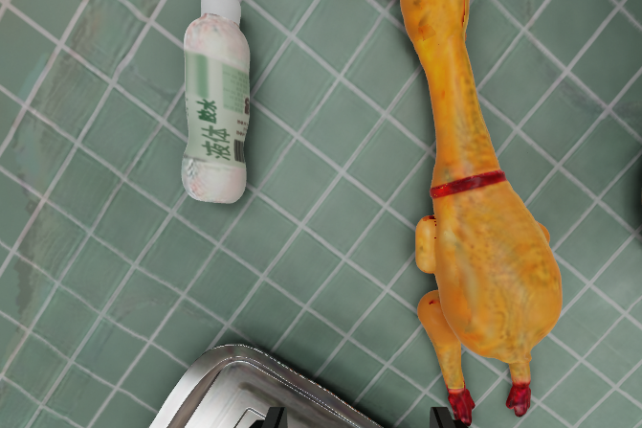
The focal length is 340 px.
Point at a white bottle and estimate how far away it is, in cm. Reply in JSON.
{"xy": [228, 74], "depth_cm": 19.3}
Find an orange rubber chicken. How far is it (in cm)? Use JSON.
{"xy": [518, 305], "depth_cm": 18.1}
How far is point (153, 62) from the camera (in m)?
0.22
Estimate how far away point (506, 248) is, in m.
0.18
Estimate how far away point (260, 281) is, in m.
0.25
